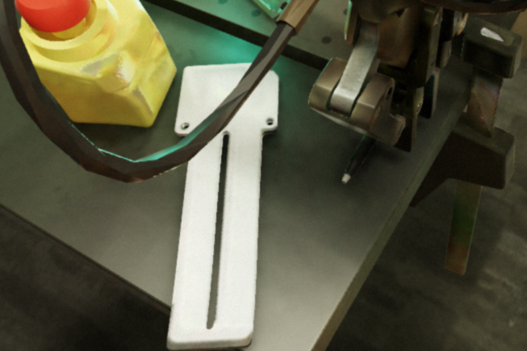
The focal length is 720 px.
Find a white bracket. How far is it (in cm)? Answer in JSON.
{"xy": [235, 264], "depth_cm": 35.6}
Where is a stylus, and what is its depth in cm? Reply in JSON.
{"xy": [360, 160], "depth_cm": 38.4}
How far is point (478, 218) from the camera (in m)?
1.209
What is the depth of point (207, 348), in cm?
33.2
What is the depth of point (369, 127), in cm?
27.4
